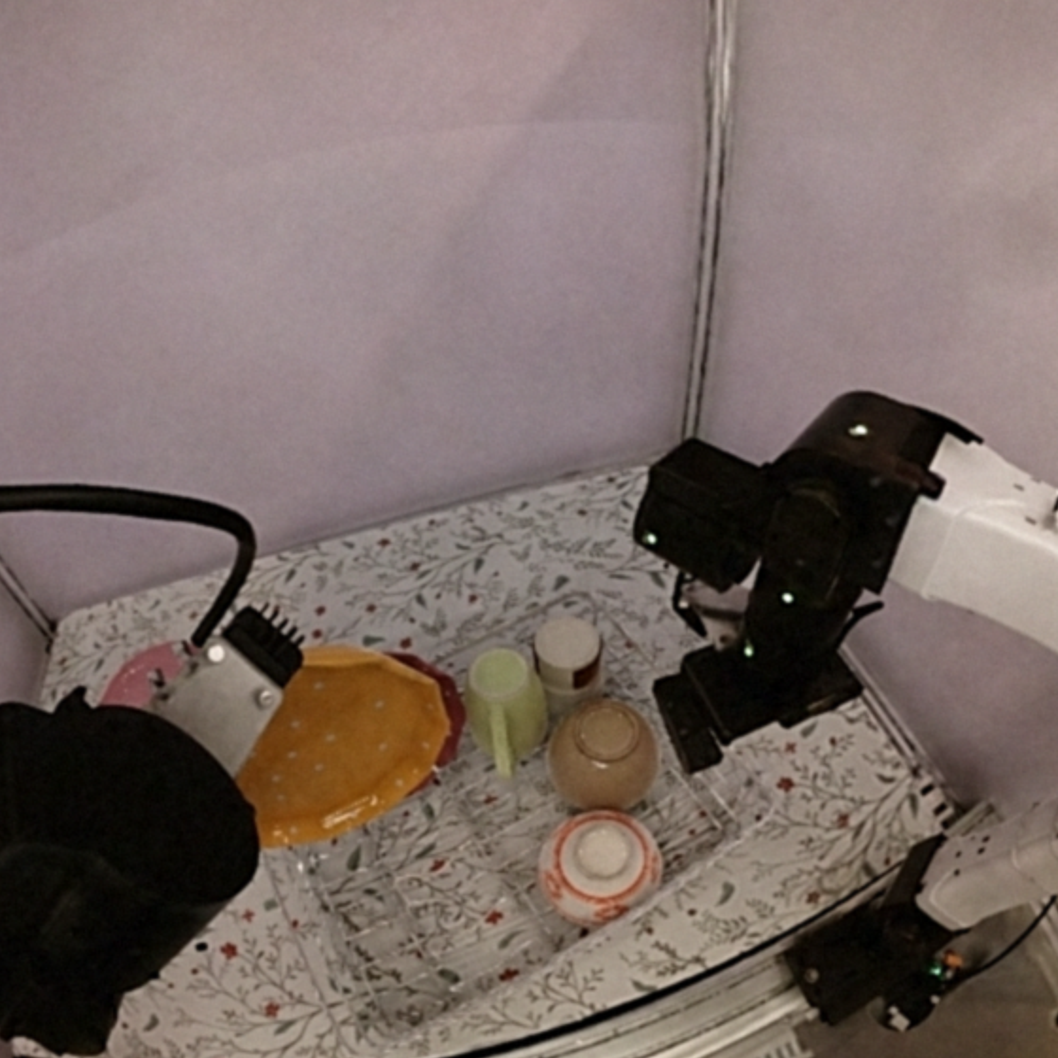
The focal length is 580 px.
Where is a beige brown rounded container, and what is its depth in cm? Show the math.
Pixel: (605, 739)
Opposite edges: (546, 755), (661, 755)
Size in pixels = 661 − 546 = 115 px
Actual size ≈ 11.0 cm
Distance = focal length × actual size / size in pixels = 580 × 11.0 / 115 = 55.5 cm
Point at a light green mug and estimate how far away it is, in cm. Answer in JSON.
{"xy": [501, 724], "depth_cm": 50.0}
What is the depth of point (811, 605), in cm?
25.8
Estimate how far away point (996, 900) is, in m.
0.249
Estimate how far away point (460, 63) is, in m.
0.498
